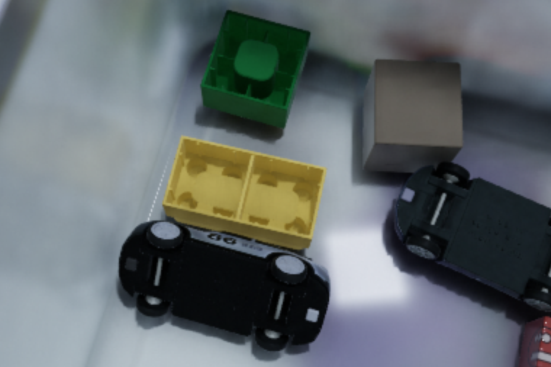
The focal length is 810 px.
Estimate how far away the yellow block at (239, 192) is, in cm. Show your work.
True size: about 4.6 cm
Endpoints: (169, 176), (318, 210)
Apparent size = sqrt((318 - 169)^2 + (210 - 176)^2) = 153 px
Depth = focal length * true size / apparent size = 810 * 4.6 / 153 = 24.4 cm
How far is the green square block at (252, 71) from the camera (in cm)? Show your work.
True size: about 3.1 cm
Endpoints: (240, 116), (267, 20)
Apparent size = sqrt((267 - 240)^2 + (116 - 20)^2) = 100 px
Depth = focal length * true size / apparent size = 810 * 3.1 / 100 = 25.1 cm
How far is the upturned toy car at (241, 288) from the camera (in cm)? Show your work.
True size: about 6.0 cm
Endpoints: (120, 254), (326, 313)
Apparent size = sqrt((326 - 120)^2 + (313 - 254)^2) = 214 px
Depth = focal length * true size / apparent size = 810 * 6.0 / 214 = 22.7 cm
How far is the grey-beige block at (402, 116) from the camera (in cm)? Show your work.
True size: about 3.1 cm
Endpoints: (363, 116), (462, 116)
Apparent size = 462 - 363 = 99 px
Depth = focal length * true size / apparent size = 810 * 3.1 / 99 = 25.4 cm
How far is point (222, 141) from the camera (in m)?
0.26
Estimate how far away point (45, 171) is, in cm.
17.4
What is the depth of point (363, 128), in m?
0.26
